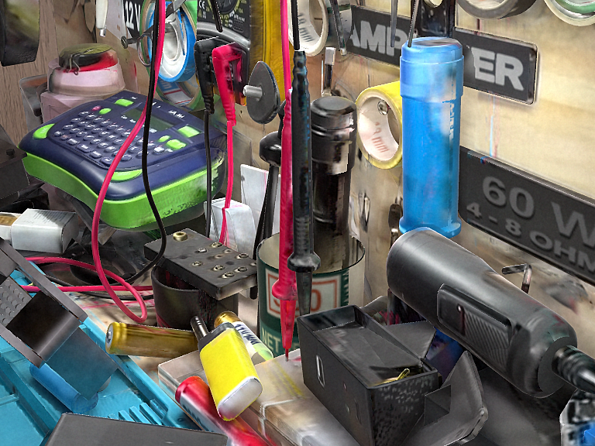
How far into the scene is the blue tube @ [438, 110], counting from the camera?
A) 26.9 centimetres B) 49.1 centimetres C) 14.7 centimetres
B
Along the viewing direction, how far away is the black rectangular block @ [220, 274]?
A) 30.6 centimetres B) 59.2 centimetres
B
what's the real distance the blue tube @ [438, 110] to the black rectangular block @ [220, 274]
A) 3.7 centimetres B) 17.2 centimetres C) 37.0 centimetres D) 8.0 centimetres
B
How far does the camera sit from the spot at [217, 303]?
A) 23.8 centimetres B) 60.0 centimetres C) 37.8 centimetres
B
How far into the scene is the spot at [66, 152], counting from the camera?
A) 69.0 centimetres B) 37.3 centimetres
A
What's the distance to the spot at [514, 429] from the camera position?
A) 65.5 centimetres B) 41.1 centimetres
B
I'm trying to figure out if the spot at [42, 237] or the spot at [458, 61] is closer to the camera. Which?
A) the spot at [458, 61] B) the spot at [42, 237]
A
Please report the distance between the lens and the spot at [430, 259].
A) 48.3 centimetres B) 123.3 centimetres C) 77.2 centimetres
A
